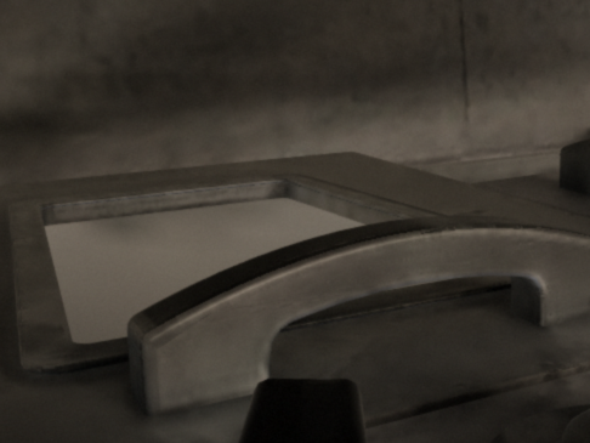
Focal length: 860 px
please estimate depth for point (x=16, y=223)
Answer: 32.1 cm.
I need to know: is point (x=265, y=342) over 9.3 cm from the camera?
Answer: Yes.
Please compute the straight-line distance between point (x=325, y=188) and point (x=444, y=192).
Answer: 5.1 cm.
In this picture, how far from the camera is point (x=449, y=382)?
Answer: 17.7 cm.
